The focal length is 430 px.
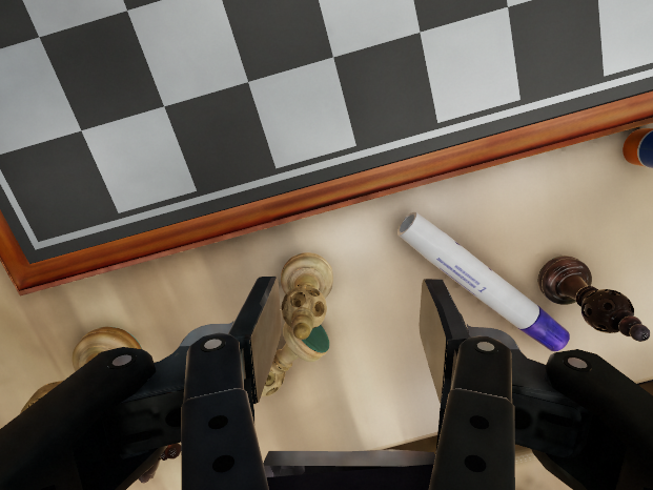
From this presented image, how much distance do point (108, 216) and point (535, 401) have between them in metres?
0.199

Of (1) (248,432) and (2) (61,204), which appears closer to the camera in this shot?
(1) (248,432)

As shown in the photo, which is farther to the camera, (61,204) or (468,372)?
(61,204)

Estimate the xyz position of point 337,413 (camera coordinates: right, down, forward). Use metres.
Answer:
(0.007, 0.107, 0.272)

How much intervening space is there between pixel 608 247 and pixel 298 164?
0.183m

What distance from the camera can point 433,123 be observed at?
200 millimetres

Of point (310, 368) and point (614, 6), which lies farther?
point (310, 368)

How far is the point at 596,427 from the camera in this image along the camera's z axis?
0.095 meters

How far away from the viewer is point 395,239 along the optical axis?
0.238m

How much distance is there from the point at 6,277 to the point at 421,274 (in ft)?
0.747

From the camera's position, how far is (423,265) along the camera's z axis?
0.795 feet

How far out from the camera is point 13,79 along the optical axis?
0.639ft

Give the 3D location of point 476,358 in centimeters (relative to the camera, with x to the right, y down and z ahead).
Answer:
(3.4, 2.5, 9.4)

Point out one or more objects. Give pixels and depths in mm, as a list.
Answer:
- white marker (515,300): 230 mm

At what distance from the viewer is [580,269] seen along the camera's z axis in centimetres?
23.2

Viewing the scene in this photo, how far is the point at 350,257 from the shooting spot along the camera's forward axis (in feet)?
0.790

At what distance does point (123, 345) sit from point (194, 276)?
5.5cm

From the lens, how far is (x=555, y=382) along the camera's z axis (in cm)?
9.0
